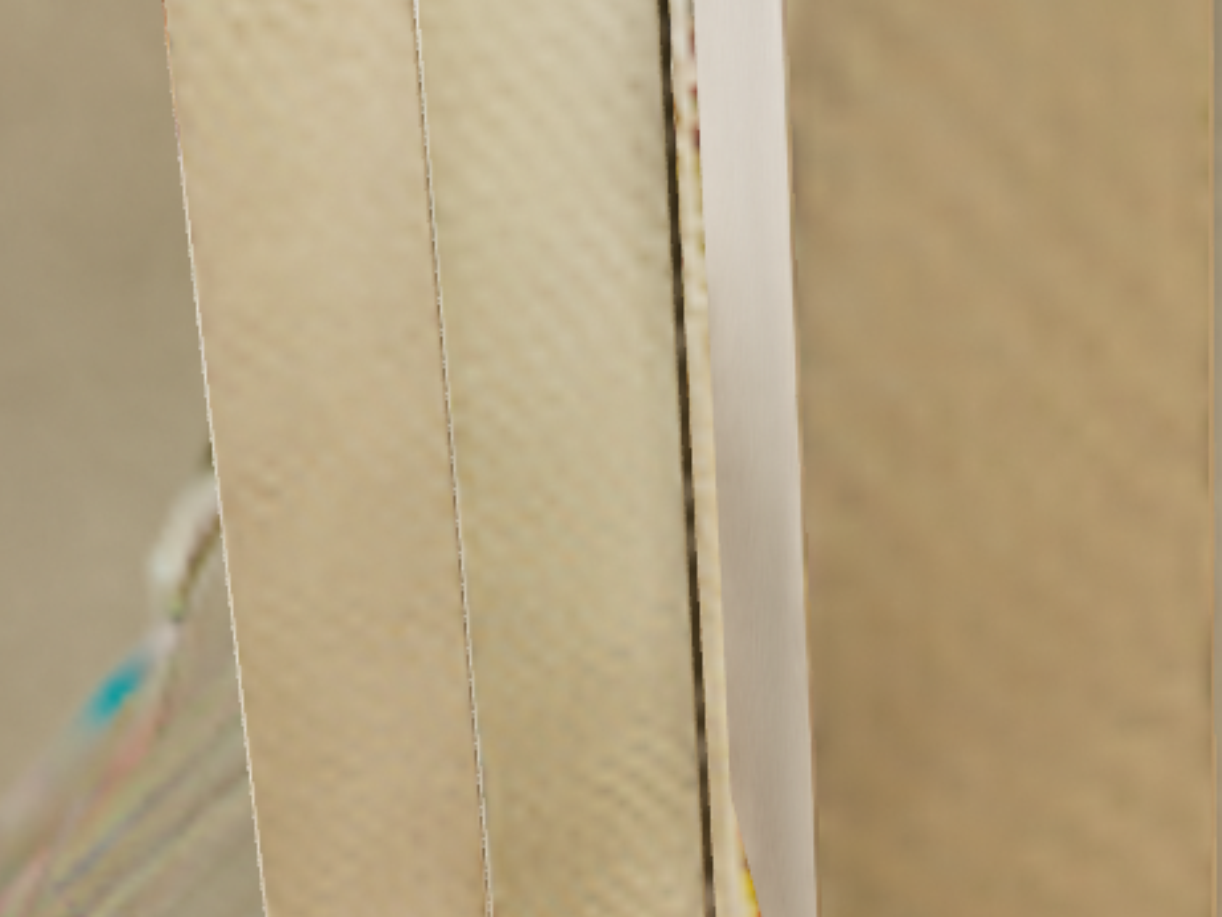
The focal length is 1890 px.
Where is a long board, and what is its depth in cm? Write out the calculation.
Position in the image: (332, 364)
Edge pixels: (218, 497), (452, 476)
Size in the image = √((452 - 218)² + (497 - 476)²) = 235 px
Actual size ≈ 2.9 cm
Depth = focal length · actual size / size in the image = 1890 · 2.9 / 235 = 23.3 cm
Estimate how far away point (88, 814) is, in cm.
42.8
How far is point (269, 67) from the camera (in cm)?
22.2
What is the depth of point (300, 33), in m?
0.221
